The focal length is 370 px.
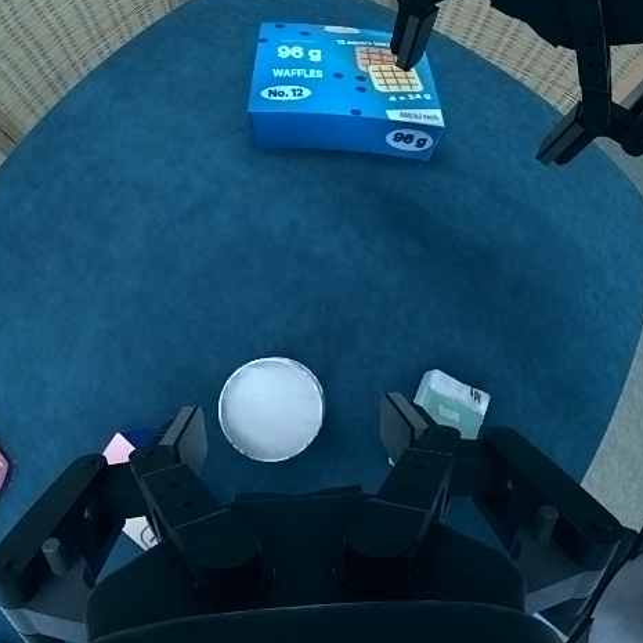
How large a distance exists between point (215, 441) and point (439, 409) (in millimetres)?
166

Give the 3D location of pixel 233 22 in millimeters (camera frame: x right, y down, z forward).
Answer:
(-94, -378, 356)

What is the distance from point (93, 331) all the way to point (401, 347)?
0.25 meters

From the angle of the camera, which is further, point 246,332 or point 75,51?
point 75,51

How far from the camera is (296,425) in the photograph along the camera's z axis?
183 mm

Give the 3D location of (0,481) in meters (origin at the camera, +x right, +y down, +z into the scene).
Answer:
(-0.284, 0.138, 0.221)

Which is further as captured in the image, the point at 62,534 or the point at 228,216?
the point at 228,216

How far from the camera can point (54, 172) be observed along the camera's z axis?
29.5cm

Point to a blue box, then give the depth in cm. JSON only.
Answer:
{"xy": [314, 101], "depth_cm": 26.9}

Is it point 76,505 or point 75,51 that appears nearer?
point 76,505

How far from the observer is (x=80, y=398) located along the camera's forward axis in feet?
0.83

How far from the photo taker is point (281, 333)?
279 millimetres

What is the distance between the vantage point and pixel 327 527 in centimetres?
6.9

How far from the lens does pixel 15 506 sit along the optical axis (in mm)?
224

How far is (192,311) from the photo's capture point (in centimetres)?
27.7

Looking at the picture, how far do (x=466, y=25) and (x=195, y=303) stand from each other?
2.428 feet

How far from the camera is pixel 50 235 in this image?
0.28 m

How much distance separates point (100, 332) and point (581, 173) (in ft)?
1.75
